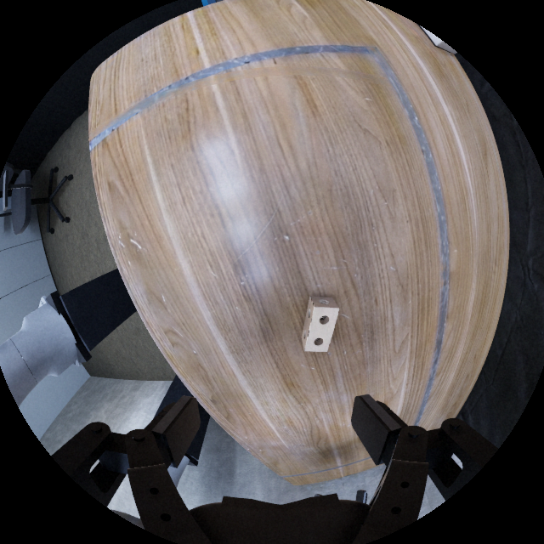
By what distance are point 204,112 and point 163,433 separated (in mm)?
282

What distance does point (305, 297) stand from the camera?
0.236 m

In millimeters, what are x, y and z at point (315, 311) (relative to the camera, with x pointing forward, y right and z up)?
(208, 47, -43)

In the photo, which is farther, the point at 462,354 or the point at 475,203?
the point at 462,354

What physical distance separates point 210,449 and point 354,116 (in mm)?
1415

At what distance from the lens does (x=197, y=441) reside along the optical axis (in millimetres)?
473

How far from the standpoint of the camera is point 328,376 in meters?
0.275

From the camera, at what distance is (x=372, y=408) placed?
0.226 ft

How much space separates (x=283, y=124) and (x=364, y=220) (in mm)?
144

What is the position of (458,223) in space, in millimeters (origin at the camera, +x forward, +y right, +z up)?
(203, 287, 74)

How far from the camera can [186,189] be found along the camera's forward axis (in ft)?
0.656

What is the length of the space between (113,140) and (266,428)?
57.9 centimetres

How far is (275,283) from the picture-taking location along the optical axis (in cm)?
23.1

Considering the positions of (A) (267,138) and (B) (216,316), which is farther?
(B) (216,316)

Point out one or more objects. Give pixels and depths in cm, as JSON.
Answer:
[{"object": "wooden block", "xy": [319, 314], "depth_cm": 20.9}]

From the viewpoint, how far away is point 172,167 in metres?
0.192

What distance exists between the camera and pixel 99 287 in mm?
374

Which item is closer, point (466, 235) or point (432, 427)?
point (466, 235)
